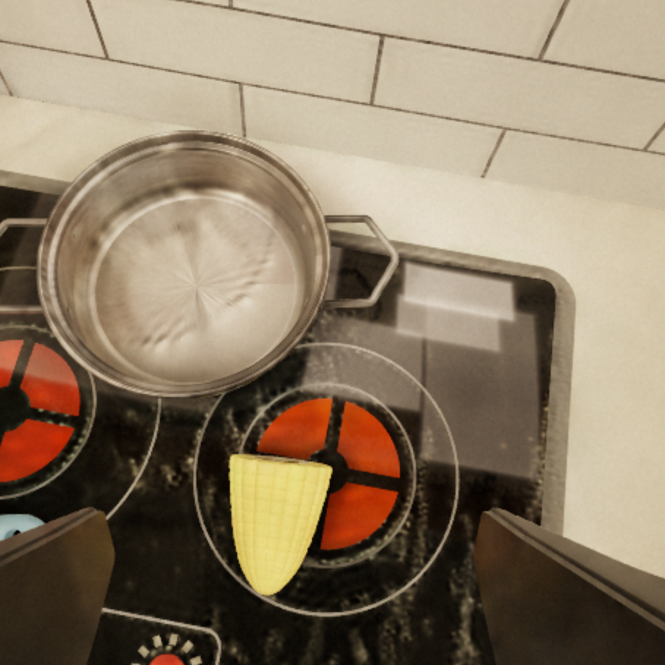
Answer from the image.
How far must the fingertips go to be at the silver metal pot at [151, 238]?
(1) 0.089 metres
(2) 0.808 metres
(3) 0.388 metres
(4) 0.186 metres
(4)
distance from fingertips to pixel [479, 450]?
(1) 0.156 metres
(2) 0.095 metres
(1)
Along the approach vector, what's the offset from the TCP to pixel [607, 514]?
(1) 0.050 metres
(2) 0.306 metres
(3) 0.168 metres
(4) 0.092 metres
(4)
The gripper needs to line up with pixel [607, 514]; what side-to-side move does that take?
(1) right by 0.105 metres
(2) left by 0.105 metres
(1)
